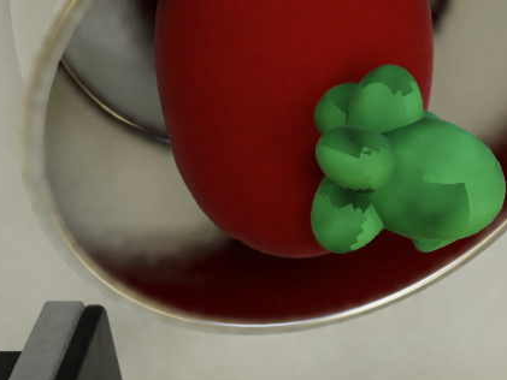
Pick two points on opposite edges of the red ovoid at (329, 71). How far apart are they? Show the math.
Actual size: about 7.4 cm
Edges: (168, 137), (432, 30)
Apparent size = sqrt((432 - 168)^2 + (137 - 30)^2) = 285 px
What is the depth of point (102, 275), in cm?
23.1
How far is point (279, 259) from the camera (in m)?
0.29
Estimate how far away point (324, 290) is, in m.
0.28
